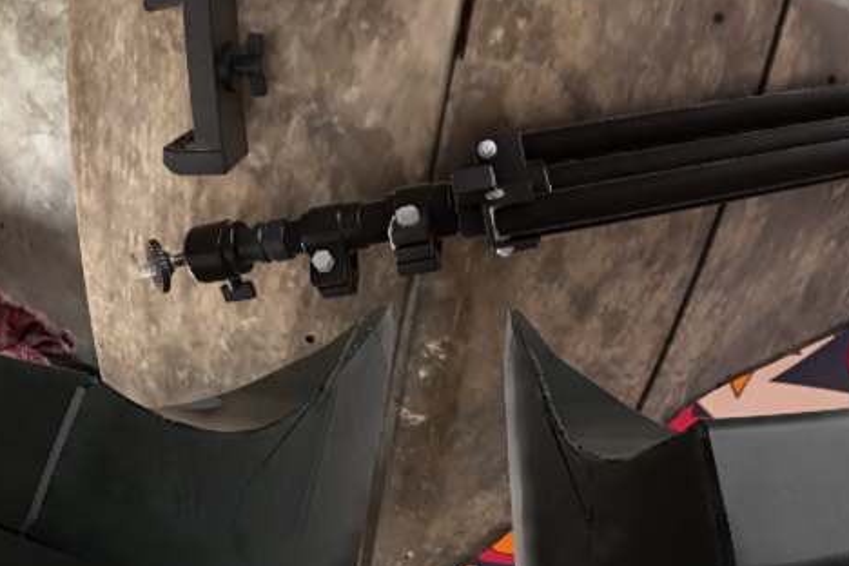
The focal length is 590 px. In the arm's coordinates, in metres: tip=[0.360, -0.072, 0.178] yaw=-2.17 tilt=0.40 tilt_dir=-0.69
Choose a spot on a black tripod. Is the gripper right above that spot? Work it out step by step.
Black tripod: pixel (510, 207)
Spot straight below the gripper: (457, 135)
Offset right in the picture ~ 0.023 m
Offset up in the picture ~ -0.014 m
Picture right, in the arm's axes = (cos(yaw), sin(yaw)) = (cos(-2.17), sin(-2.17)) = (-0.564, -0.826)
Picture up, in the arm's axes = (-sin(yaw), cos(yaw)) = (0.826, -0.564)
Move = offset right * picture right + offset up * picture up = 0.023 * (-0.564, -0.826) + (-0.014) * (0.826, -0.564) = (-0.025, -0.011) m
Target = tip + move = (0.360, -0.072) + (-0.025, -0.011) = (0.335, -0.083) m
Length of the move = sqrt((-0.025)**2 + (-0.011)**2) = 0.027 m
Lined up (within 0.02 m)? 0.027 >= 0.02, so no
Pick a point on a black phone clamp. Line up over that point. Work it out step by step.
Black phone clamp: pixel (218, 153)
Spot straight below the gripper: (457, 135)
Offset right in the picture ~ -0.102 m
Offset up in the picture ~ 0.001 m
Picture right, in the arm's axes = (cos(yaw), sin(yaw)) = (cos(-2.17), sin(-2.17)) = (-0.564, -0.826)
Picture up, in the arm's axes = (-sin(yaw), cos(yaw)) = (0.826, -0.564)
Move = offset right * picture right + offset up * picture up = -0.102 * (-0.564, -0.826) + 0.001 * (0.826, -0.564) = (0.058, 0.084) m
Target = tip + move = (0.360, -0.072) + (0.058, 0.084) = (0.418, 0.012) m
Length of the move = sqrt(0.058**2 + 0.084**2) = 0.102 m
Lined up before moving (within 0.02 m)? 0.102 >= 0.02, so no
